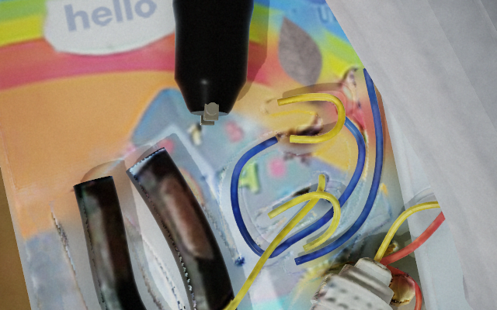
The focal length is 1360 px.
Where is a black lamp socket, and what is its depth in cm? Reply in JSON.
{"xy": [217, 84], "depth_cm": 56.7}
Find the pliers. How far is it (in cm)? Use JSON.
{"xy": [199, 238], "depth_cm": 57.4}
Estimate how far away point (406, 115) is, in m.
0.301
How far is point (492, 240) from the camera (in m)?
0.310
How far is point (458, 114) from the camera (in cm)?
27.2
